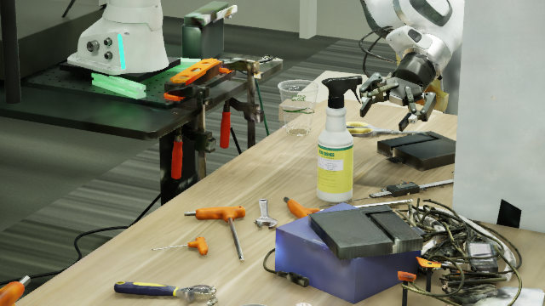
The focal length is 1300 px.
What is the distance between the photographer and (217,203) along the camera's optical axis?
252.7 cm

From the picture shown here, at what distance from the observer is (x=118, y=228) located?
2.925 meters

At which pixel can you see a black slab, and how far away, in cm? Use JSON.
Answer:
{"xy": [354, 225], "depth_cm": 216.3}

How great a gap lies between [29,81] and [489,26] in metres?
1.037

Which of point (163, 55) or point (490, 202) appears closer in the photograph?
point (490, 202)

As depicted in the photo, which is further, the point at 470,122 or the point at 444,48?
the point at 444,48

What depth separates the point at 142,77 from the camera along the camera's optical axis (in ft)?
9.049

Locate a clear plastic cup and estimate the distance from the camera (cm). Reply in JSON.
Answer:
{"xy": [302, 93], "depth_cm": 286.3}

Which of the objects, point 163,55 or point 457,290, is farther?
point 163,55

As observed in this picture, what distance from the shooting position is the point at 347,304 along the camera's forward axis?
6.930ft

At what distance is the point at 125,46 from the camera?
2754 millimetres

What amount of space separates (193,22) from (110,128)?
430 millimetres

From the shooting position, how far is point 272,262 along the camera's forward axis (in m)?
2.268

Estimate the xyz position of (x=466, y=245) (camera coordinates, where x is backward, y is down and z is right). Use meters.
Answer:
(-2.270, 0.161, 0.337)

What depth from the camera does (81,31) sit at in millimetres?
2984

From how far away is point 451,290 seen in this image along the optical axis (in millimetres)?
2114

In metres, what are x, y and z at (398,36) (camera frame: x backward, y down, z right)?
(-2.628, -0.234, 0.253)

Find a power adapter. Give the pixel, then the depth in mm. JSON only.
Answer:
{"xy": [473, 247], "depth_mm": 2256}

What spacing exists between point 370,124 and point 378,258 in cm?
90.8

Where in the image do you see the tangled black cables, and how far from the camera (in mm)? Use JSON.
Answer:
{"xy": [441, 247], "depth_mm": 2287}

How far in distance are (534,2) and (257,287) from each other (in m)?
0.696

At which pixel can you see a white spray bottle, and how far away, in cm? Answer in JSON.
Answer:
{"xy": [335, 163], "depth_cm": 250.7}
